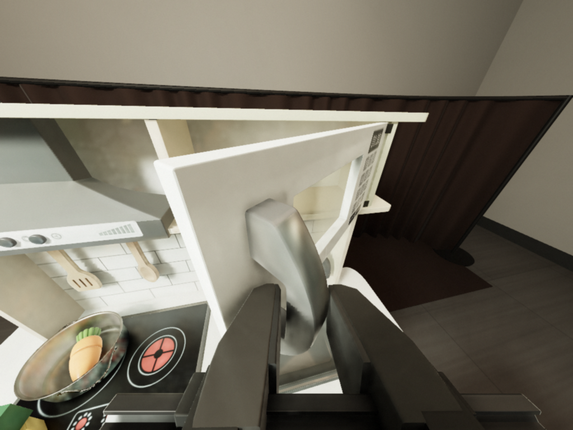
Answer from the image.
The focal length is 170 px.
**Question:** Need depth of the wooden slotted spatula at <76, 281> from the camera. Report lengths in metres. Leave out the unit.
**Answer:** 0.318

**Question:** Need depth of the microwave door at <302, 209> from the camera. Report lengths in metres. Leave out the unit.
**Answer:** 0.114

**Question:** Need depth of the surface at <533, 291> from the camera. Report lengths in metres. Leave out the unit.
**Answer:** 1.069

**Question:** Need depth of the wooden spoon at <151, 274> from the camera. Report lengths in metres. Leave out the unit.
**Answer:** 0.345

